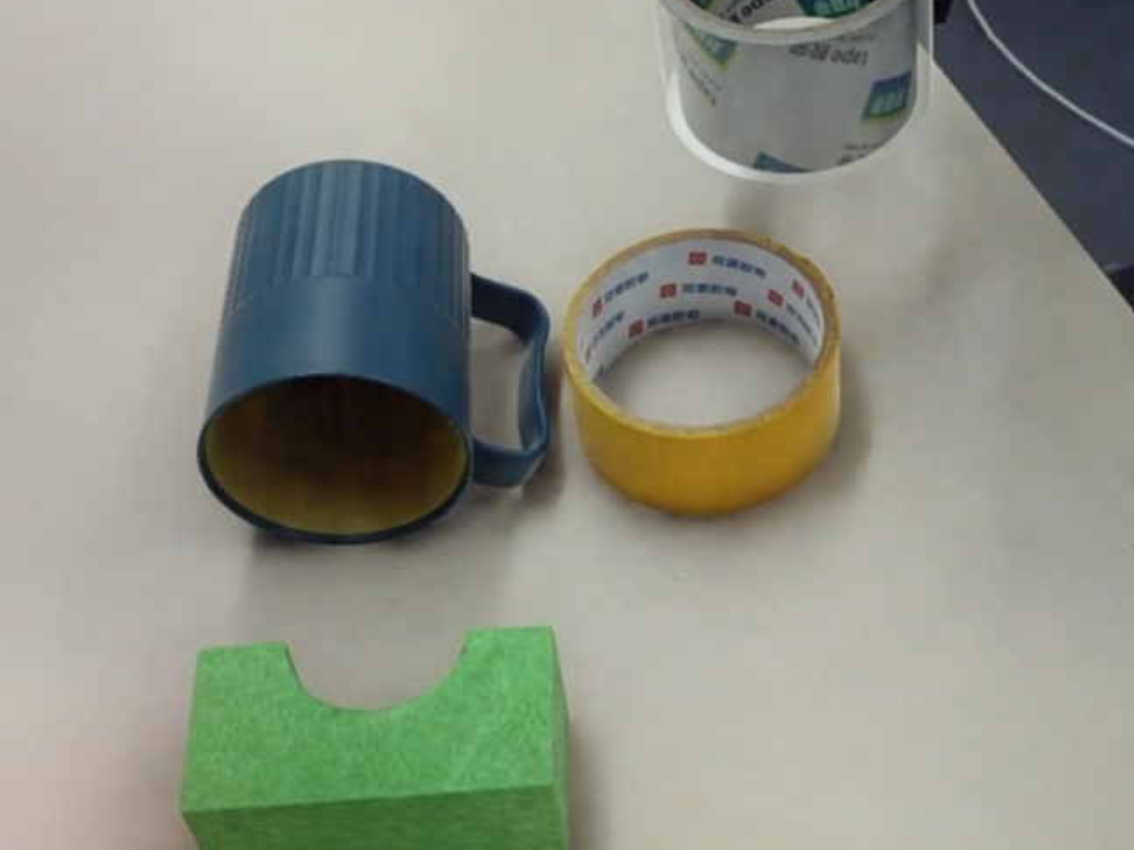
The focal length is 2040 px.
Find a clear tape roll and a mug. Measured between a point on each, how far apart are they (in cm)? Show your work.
Clear tape roll: at (763, 79), depth ≈ 62.8 cm
Mug: at (337, 386), depth ≈ 68.0 cm
Gap across the image ≈ 17.0 cm
Depth gap = 68.0 - 62.8 = 5.2 cm
Straight-line distance = √(gap across the image² + depth gap²) = √(17.0² + 5.2²) = 17.8 cm
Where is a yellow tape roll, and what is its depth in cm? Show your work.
Location: (751, 277)
Opposite edges: (701, 228), (701, 515)
Apparent size = 515 - 228 = 287 px
Real size ≈ 9.5 cm
Distance from the camera = focal length × real size / apparent size = 2040 × 9.5 / 287 = 67.5 cm
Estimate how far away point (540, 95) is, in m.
0.77
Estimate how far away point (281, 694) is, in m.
0.55
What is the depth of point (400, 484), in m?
0.65
